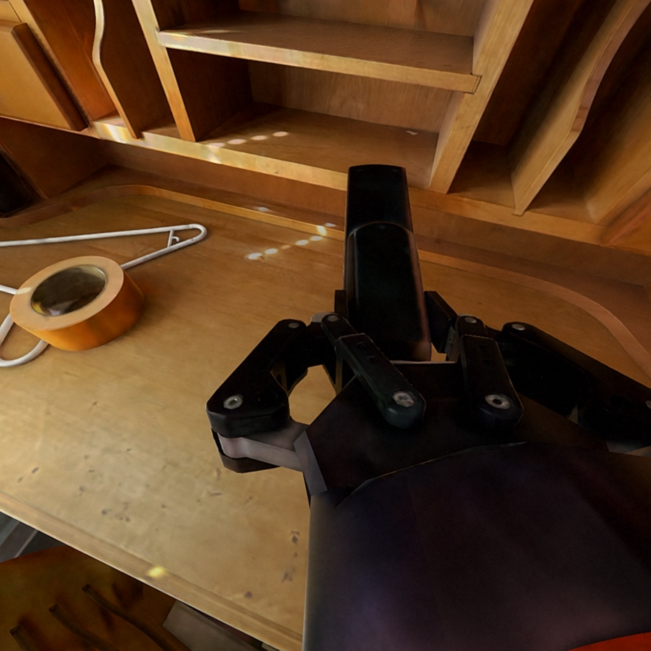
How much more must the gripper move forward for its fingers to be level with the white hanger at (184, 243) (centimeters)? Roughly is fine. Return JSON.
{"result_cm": 28}

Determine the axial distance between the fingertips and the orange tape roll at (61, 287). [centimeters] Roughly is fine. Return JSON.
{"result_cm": 16}

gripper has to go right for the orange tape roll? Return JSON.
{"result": false}

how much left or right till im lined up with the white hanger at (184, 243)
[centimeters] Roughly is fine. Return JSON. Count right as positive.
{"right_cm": -27}

